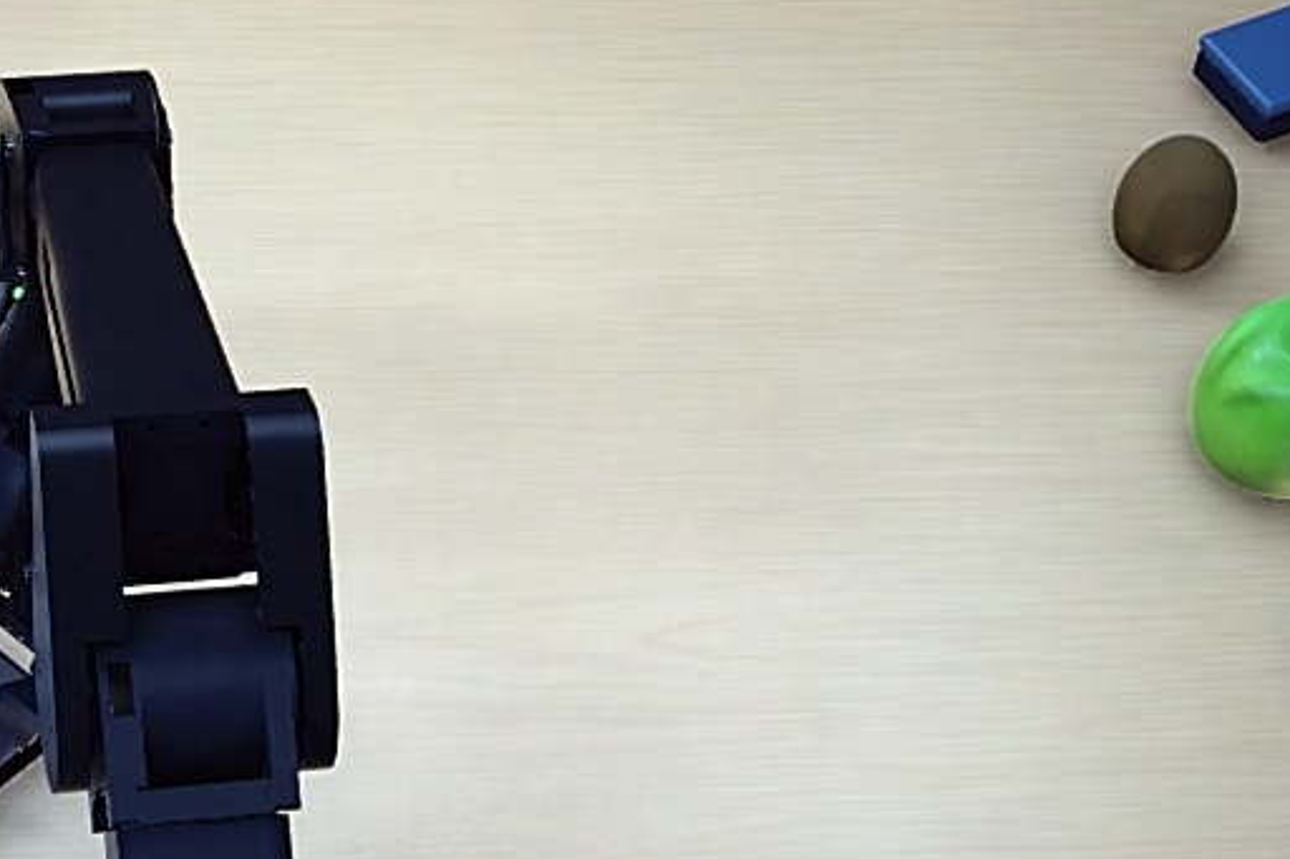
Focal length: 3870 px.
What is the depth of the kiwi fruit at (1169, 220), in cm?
168.6
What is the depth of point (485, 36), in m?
1.771
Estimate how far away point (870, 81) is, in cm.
177.9
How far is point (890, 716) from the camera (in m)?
1.535
